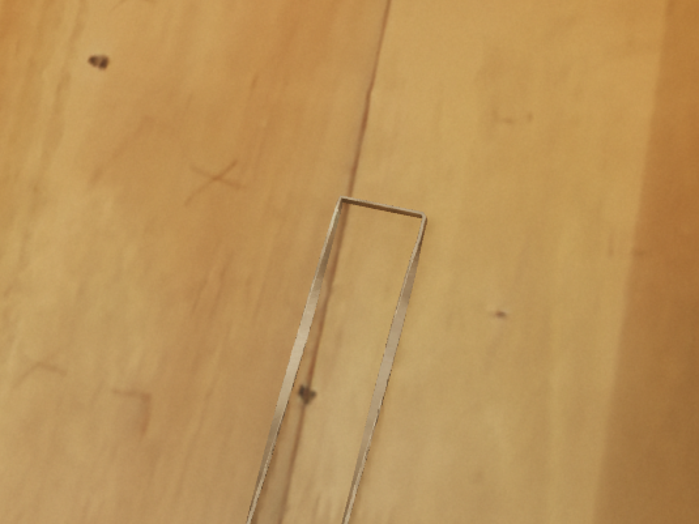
pixel <597, 335> camera distance	41.6 cm
sensor-to-pixel <486, 322> distance	41.9 cm
pixel <149, 506> to pixel <486, 322> straight line	9.8 cm
pixel <11, 191> → pixel <597, 335> length	16.2 cm
Distance (pixel <327, 442>, pixel <111, 246>)	8.0 cm
depth of pixel <111, 246>	43.5 cm
camera range to pixel <149, 506>	40.8 cm
